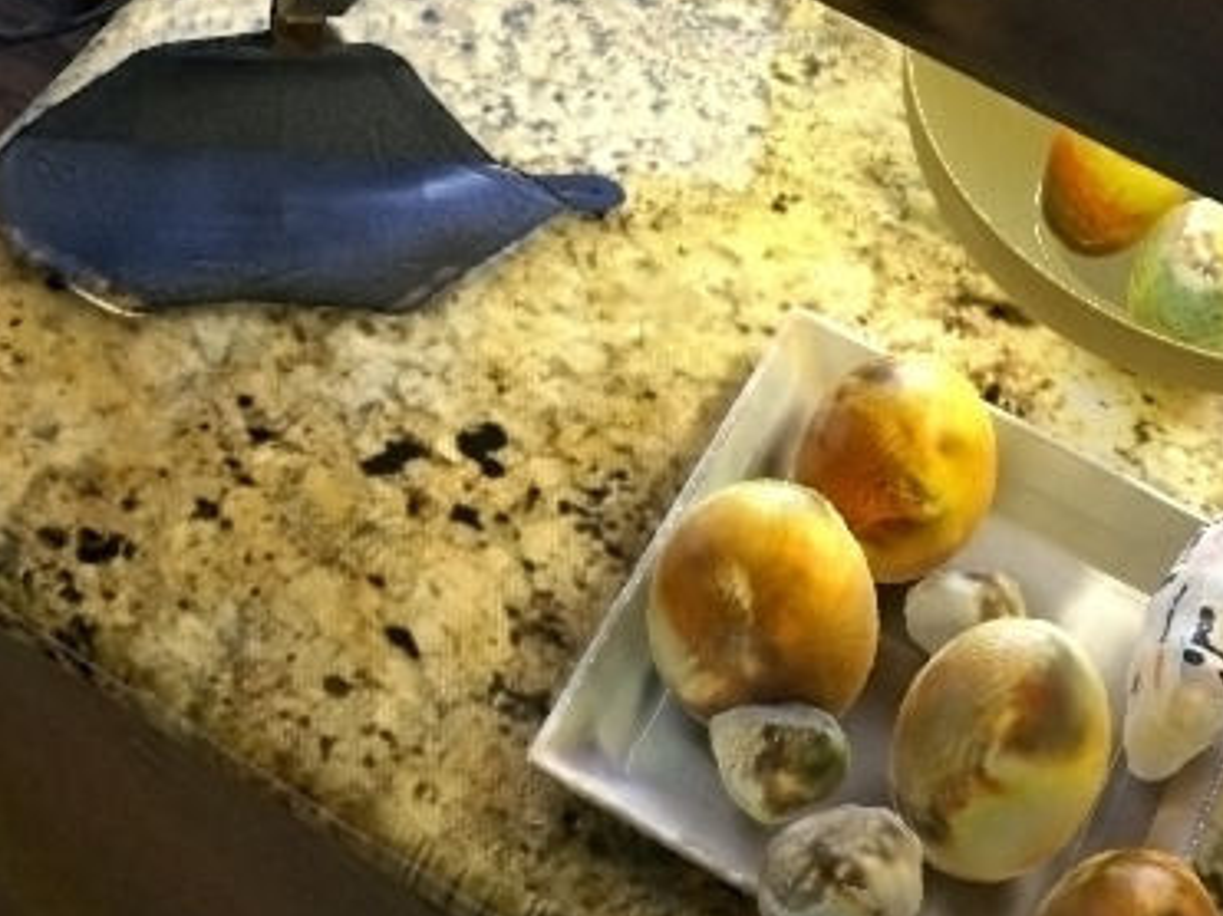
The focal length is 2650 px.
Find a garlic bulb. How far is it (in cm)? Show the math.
Location: (776, 756)
Endpoints: (722, 778), (843, 733)
Size in the image = sqrt((843 - 722)^2 + (778 - 733)^2) = 129 px
Physical size: about 5.1 cm
Distance = focal length * physical size / size in the image = 2650 * 5.1 / 129 = 104.8 cm
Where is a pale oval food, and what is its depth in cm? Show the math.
Location: (1013, 743)
Endpoints: (1000, 620), (1000, 878)
Size in the image = 878 - 620 = 258 px
Physical size: about 9.9 cm
Distance = focal length * physical size / size in the image = 2650 * 9.9 / 258 = 101.7 cm
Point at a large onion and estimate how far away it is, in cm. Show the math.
Location: (782, 637)
Endpoints: (649, 607), (876, 595)
Size in the image = sqrt((876 - 649)^2 + (607 - 595)^2) = 227 px
Physical size: about 8.9 cm
Distance = focal length * physical size / size in the image = 2650 * 8.9 / 227 = 103.9 cm
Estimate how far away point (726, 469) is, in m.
1.133
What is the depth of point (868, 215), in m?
1.261
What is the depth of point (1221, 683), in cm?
100.6
